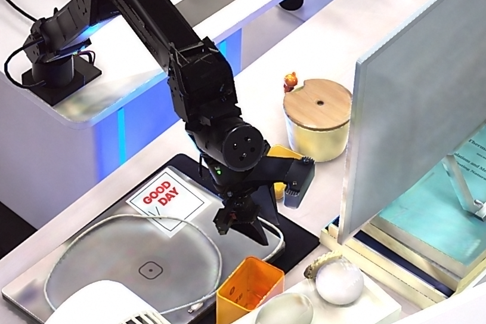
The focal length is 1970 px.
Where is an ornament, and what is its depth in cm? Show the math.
Pixel: (344, 282)
Edge pixels: (317, 259), (356, 298)
Size in the image = sqrt((356 - 317)^2 + (298 - 259)^2) = 55 px
True size: about 7.3 cm
Depth = focal length * true size / size in the image = 1970 * 7.3 / 55 = 261.5 cm
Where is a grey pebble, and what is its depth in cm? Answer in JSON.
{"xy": [279, 321], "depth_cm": 249.3}
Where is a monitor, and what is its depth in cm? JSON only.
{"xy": [439, 98], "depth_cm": 250.6}
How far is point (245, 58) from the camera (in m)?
4.160
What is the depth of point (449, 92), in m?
2.523
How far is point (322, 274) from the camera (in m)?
2.557
